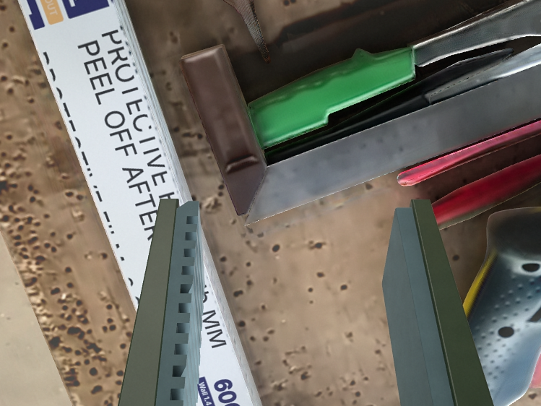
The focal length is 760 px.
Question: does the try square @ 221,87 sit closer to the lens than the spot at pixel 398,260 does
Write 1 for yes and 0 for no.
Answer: 0

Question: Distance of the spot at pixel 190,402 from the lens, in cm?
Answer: 12.2 centimetres

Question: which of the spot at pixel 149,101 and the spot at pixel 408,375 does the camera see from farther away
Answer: The spot at pixel 149,101

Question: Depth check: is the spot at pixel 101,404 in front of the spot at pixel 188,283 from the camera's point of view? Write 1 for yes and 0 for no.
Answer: 0

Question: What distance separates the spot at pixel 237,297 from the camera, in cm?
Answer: 49.5 centimetres

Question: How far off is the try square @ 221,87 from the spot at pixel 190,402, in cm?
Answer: 32.2 centimetres

